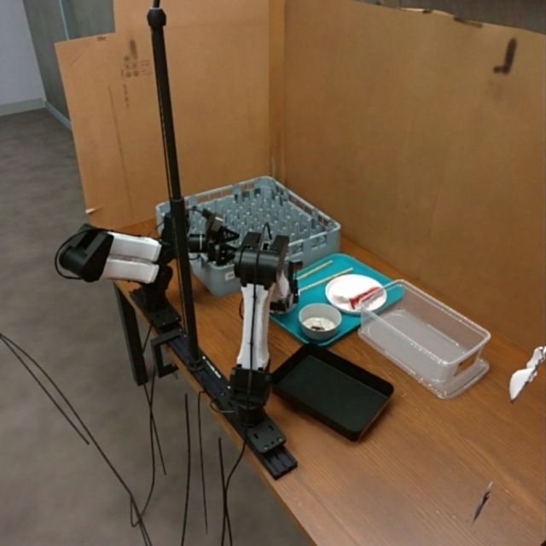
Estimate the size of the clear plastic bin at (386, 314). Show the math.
Real span ≈ 33.4 cm
Edge pixels: (363, 297), (473, 365)
Span in pixels = √((473 - 363)² + (365 - 297)²) = 129 px
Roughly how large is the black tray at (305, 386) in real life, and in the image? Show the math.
Real span ≈ 27.7 cm
Edge pixels: (285, 360), (377, 416)
Span in pixels = √((377 - 285)² + (416 - 360)²) = 108 px
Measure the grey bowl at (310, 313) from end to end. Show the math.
Real span ≈ 11.5 cm
Edge pixels: (300, 321), (340, 321)
Span in pixels = 340 - 300 = 40 px
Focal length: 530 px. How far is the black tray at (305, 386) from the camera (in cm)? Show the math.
Distance from the camera = focal length · real span / span in pixels = 530 · 27.7 / 108 = 135.9 cm
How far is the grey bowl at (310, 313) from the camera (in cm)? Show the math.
Distance from the camera = focal length · real span / span in pixels = 530 · 11.5 / 40 = 152.4 cm
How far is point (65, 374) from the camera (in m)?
2.41
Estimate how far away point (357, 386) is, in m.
1.35
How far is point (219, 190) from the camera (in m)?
2.05
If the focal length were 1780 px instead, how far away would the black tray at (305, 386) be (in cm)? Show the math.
Distance from the camera = focal length · real span / span in pixels = 1780 · 27.7 / 108 = 456.5 cm
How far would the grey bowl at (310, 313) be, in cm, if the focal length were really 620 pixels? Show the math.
Distance from the camera = focal length · real span / span in pixels = 620 · 11.5 / 40 = 178.2 cm
